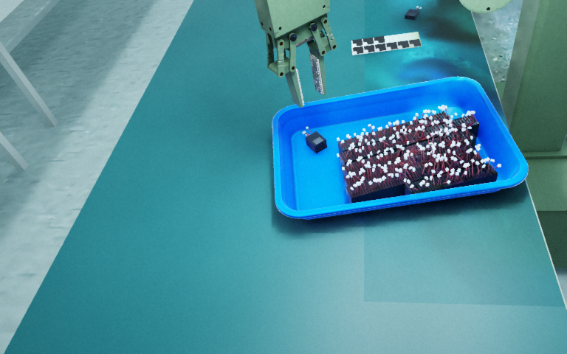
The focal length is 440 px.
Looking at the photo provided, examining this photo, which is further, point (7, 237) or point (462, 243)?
point (7, 237)

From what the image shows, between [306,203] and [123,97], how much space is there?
201.7 centimetres

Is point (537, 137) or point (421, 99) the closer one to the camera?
point (421, 99)

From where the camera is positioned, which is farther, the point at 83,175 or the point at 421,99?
the point at 83,175

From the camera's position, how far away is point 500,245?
60.6cm

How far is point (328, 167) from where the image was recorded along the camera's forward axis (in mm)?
765

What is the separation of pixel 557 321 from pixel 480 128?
0.333m

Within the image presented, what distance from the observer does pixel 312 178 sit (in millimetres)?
753

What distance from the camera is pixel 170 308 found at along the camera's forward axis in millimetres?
636

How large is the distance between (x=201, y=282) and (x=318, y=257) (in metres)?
0.176

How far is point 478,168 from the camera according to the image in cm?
64.8

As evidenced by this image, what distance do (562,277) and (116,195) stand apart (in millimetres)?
1270

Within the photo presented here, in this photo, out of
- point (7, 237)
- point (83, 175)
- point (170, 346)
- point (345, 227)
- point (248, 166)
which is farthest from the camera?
point (83, 175)

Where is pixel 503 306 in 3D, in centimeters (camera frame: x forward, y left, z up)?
(55.1, -27.3, -16.1)

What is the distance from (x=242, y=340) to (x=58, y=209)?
5.359 ft

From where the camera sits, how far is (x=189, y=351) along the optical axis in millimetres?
587

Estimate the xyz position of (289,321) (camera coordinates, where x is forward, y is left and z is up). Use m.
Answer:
(0.589, -0.008, -0.192)

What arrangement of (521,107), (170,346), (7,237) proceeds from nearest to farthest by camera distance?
(170,346)
(521,107)
(7,237)

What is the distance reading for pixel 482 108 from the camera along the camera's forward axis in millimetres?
744

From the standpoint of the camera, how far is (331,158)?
30.59 inches

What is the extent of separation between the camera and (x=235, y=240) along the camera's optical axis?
0.696 metres

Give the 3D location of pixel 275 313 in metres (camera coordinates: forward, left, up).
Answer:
(0.601, 0.012, -0.185)

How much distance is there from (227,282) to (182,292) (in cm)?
6.8
